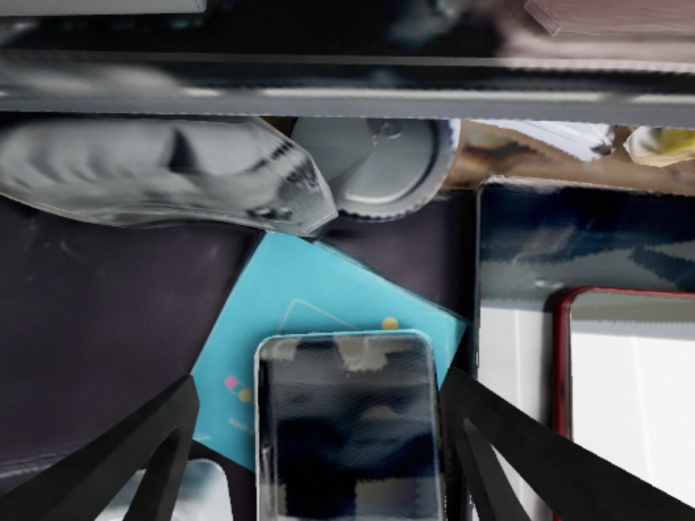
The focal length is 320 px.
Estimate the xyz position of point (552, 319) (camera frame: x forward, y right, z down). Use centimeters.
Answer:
(13.0, 7.7, 2.2)

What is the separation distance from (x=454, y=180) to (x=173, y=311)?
0.131m

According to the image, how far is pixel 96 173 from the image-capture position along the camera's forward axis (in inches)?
3.28

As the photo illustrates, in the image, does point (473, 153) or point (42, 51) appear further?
point (473, 153)

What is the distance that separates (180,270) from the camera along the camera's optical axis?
128mm

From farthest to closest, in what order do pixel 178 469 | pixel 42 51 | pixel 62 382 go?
1. pixel 62 382
2. pixel 178 469
3. pixel 42 51

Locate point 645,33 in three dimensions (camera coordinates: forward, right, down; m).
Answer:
(0.051, 0.044, -0.034)

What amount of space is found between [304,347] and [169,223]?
75 mm

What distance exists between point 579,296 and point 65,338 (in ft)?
0.654

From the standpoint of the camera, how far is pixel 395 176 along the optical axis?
0.410ft

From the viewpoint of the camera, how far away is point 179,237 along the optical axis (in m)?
0.129

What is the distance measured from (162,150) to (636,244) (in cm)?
17.1

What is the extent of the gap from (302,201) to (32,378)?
13.2cm

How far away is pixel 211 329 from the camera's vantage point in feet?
0.414

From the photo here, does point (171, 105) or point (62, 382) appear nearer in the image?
point (171, 105)

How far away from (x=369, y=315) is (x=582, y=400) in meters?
0.078

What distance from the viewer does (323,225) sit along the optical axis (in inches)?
4.93

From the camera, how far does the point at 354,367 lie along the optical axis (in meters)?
0.121

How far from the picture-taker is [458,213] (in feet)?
0.460

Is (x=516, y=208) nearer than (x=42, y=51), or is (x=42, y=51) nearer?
(x=42, y=51)

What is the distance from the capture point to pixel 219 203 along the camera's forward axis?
0.305ft

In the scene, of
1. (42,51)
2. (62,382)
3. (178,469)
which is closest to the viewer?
(42,51)

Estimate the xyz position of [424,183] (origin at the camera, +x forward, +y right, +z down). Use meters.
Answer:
(0.126, 0.029, -0.030)
